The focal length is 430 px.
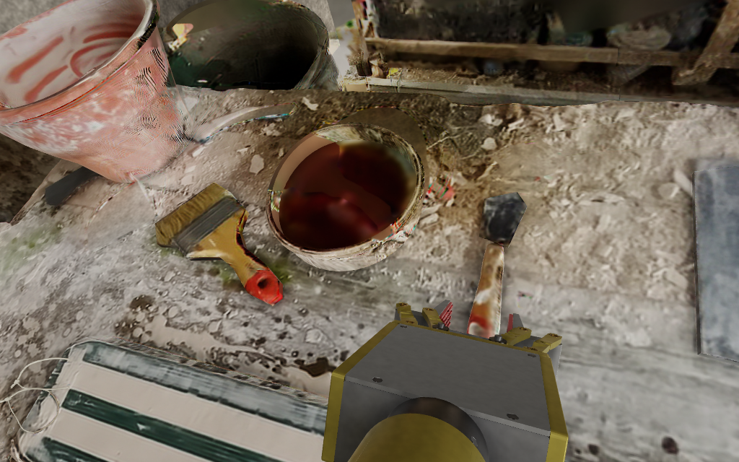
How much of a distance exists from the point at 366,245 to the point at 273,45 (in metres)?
1.040

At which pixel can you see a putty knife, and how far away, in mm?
(495, 225), 477 mm

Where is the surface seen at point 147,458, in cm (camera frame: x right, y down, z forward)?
(-20.9, 21.3, 40.7)

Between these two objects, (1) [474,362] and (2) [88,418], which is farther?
(2) [88,418]

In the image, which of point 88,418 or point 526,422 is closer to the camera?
point 526,422

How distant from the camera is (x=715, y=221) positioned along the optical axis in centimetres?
42.6

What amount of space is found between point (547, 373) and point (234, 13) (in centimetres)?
128.7

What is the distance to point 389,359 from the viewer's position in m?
0.200

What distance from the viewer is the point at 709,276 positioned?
1.312 feet

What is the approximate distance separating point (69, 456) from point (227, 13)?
1.138 meters

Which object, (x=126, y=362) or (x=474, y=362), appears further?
(x=126, y=362)

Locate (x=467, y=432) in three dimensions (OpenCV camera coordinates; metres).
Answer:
(0.034, 0.070, 0.151)

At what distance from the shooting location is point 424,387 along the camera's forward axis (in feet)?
0.577

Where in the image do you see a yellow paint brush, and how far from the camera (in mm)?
(213,229), 540 mm

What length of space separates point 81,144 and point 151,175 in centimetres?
11.5

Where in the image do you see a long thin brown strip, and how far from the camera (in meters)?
(592,56), 1.518 meters

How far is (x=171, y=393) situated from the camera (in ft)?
1.419

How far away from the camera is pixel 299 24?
1.171 m

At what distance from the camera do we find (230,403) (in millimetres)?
415

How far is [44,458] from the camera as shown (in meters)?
0.428
